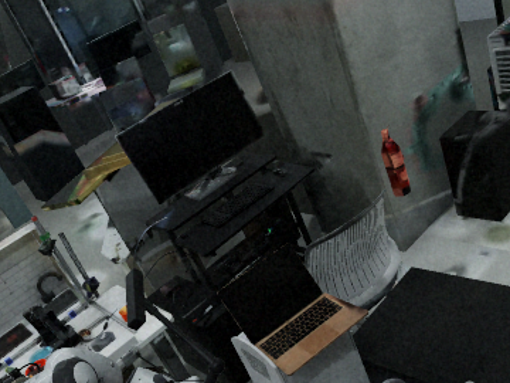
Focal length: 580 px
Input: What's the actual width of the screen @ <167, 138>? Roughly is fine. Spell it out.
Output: Fifty-three centimetres
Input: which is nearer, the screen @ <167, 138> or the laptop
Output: The laptop
